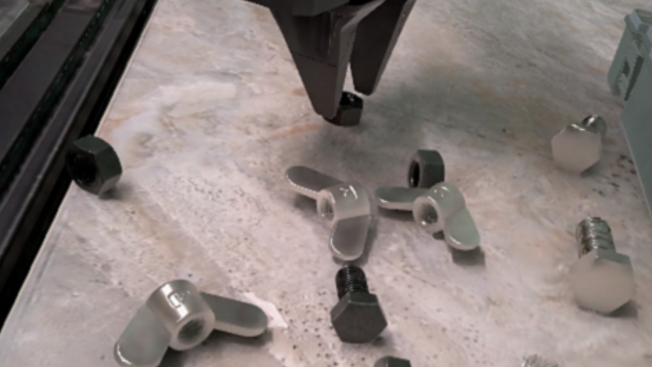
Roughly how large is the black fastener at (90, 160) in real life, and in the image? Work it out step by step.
Real size ≈ 2.3 cm
Opposite edges: (80, 138), (106, 191)
Apparent size = √((106 − 80)² + (191 − 138)²) = 59 px
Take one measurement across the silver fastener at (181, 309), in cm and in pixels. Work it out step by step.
Real size ≈ 2.3 cm
Opposite edges: (172, 281), (193, 346)
Apparent size = √((193 − 172)² + (346 − 281)²) = 68 px
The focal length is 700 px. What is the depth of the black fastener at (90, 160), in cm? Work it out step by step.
Distance = focal length × real size / apparent size = 700 × 2.3 / 59 = 27.3 cm
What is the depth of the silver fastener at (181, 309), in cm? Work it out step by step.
Distance = focal length × real size / apparent size = 700 × 2.3 / 68 = 23.7 cm
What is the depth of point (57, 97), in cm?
36.5
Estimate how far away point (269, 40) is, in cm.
45.0
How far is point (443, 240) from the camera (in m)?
0.31
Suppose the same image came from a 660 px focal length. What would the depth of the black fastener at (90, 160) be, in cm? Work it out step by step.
Distance = focal length × real size / apparent size = 660 × 2.3 / 59 = 25.7 cm
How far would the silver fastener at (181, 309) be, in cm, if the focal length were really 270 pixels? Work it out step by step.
Distance = focal length × real size / apparent size = 270 × 2.3 / 68 = 9.1 cm
